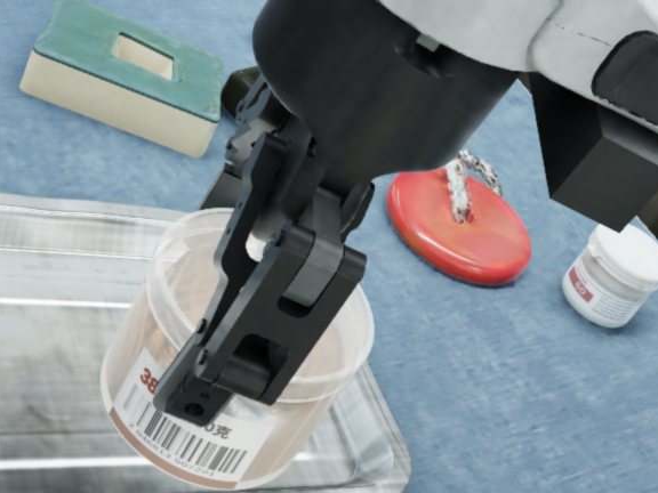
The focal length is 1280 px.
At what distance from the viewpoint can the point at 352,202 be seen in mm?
377

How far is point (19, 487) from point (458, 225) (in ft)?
1.13

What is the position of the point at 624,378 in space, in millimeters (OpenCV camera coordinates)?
(174, 78, 752)

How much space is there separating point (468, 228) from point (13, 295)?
0.968 ft

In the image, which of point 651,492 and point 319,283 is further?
point 651,492

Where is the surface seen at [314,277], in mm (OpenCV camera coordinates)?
(-4, 9, 357)

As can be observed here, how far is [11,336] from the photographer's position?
569 mm

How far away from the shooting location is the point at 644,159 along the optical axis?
35.7 centimetres

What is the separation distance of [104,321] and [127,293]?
0.02 m

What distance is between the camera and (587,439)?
694mm

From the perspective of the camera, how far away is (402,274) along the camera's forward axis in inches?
28.85

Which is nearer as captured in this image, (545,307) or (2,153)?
(2,153)

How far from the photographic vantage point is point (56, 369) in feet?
1.86

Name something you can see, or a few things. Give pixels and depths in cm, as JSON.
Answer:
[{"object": "small white jar", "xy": [606, 290], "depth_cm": 76.4}, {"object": "red disc", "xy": [495, 240], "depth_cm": 77.4}]

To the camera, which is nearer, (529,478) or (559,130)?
(559,130)

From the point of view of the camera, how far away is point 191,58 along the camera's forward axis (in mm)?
749

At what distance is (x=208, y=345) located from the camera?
38.1 cm

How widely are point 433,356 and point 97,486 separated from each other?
0.23 metres
